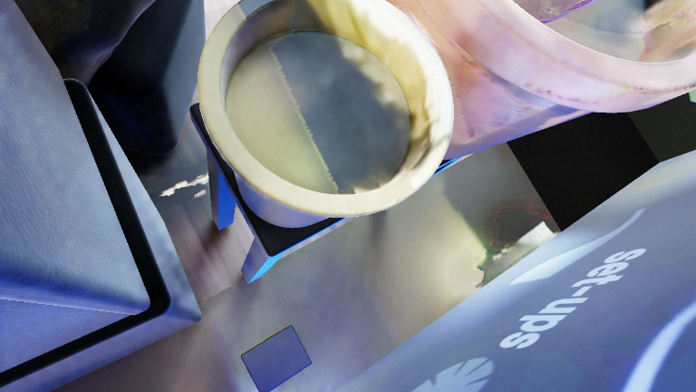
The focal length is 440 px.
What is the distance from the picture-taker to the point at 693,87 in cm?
20.7

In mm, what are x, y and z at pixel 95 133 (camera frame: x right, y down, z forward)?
(-167, -41, 290)

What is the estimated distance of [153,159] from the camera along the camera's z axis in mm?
720

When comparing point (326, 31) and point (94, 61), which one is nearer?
point (326, 31)

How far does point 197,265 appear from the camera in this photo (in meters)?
0.696

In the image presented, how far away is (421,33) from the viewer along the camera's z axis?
0.233 meters

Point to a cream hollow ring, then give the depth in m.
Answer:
[363, 73], 0.250 m

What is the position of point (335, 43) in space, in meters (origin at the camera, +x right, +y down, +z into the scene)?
(-0.007, -0.088, 0.251)

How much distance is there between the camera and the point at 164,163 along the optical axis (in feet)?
2.371

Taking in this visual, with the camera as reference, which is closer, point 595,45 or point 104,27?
point 595,45

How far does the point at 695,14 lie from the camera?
258mm

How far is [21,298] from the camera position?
0.366 ft

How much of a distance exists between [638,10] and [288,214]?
27.0cm

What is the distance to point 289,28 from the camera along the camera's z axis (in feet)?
0.796

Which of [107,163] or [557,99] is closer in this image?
[557,99]

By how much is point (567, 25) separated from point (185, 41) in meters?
0.478

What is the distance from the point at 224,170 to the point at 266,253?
0.234 ft

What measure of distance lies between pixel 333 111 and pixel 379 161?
36 mm
